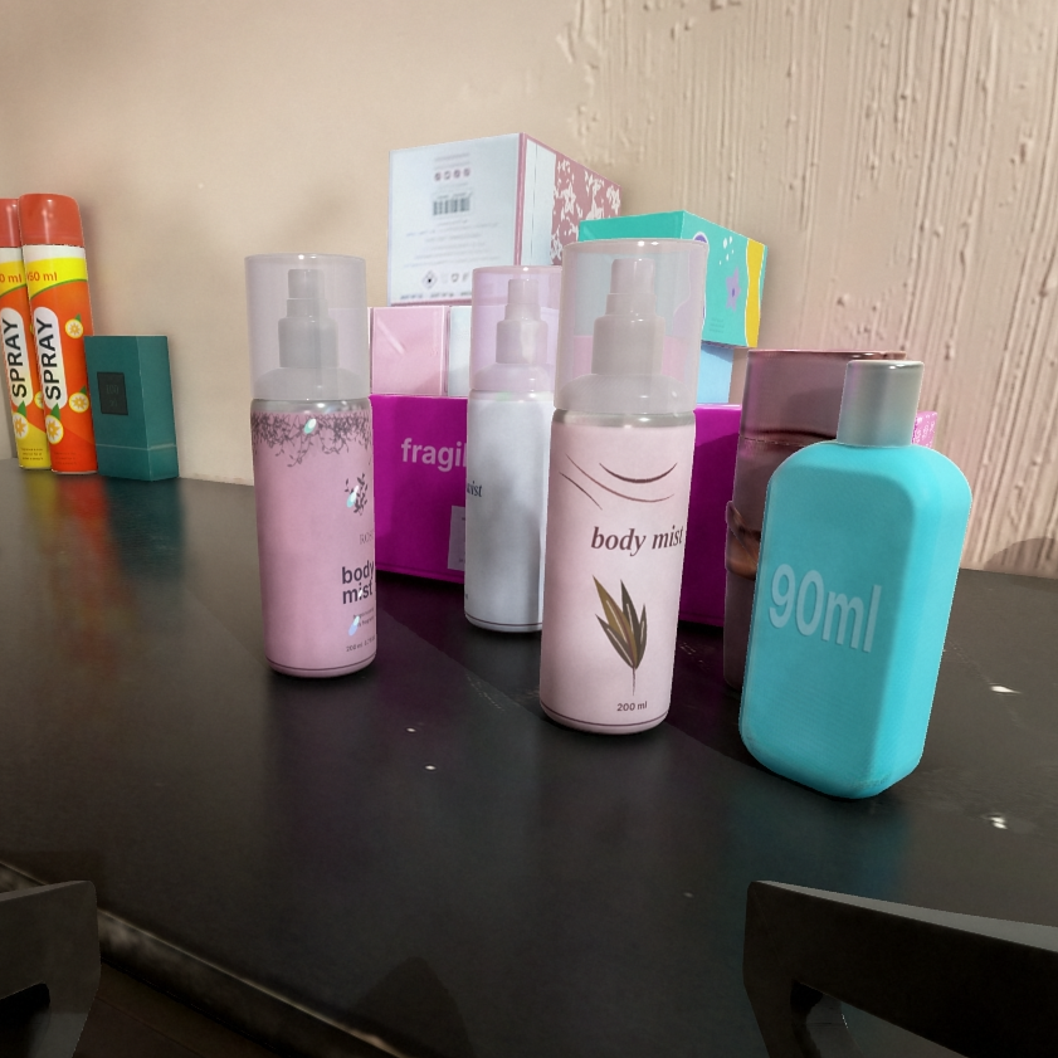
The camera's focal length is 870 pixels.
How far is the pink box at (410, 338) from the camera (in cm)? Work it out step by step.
Physical size ~ 5.0 cm
Edge pixels: (409, 394), (411, 307)
Size in the image = sqrt((411 - 409)**2 + (394 - 307)**2) = 87 px
Distance = focal length * physical size / size in the image = 870 * 5.0 / 87 = 50.0 cm
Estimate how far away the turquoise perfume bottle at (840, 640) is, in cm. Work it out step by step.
Physical size ~ 11.2 cm
Edge pixels: (812, 787), (878, 446)
Size in the image = sqrt((878 - 812)**2 + (787 - 446)**2) = 347 px
Distance = focal length * physical size / size in the image = 870 * 11.2 / 347 = 28.1 cm
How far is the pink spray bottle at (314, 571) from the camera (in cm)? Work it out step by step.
Physical size ~ 11.9 cm
Edge pixels: (311, 400), (316, 677)
Size in the image = sqrt((316 - 311)**2 + (677 - 400)**2) = 277 px
Distance = focal length * physical size / size in the image = 870 * 11.9 / 277 = 37.4 cm
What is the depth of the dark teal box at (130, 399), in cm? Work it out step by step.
Physical size ~ 14.2 cm
Edge pixels: (125, 335), (138, 479)
Size in the image = sqrt((138 - 125)**2 + (479 - 335)**2) = 145 px
Distance = focal length * physical size / size in the image = 870 * 14.2 / 145 = 85.2 cm
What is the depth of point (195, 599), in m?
0.504
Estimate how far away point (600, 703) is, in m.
0.326
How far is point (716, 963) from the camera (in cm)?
21.4
